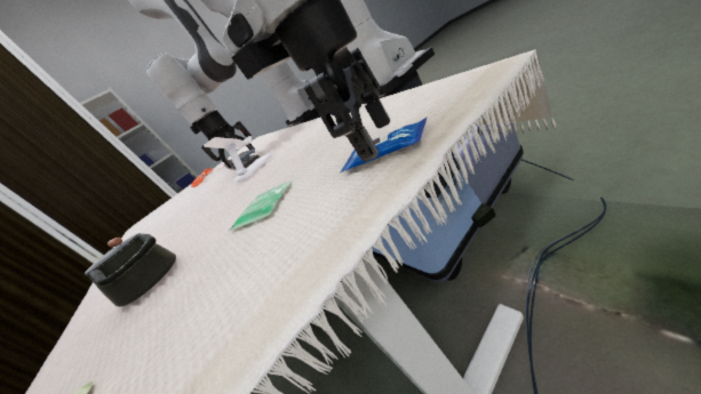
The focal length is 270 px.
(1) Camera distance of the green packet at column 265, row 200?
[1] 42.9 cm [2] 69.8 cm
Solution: 1
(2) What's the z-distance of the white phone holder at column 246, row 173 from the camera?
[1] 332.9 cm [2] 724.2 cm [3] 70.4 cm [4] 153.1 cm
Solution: 3
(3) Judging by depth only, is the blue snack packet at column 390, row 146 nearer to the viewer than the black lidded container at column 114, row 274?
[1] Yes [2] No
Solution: 1
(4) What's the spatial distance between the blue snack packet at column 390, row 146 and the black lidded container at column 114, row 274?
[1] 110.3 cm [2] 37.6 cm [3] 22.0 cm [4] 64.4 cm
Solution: 2
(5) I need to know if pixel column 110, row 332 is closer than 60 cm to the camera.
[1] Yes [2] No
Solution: 1
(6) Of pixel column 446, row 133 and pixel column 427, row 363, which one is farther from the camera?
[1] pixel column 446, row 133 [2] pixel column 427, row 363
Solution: 2
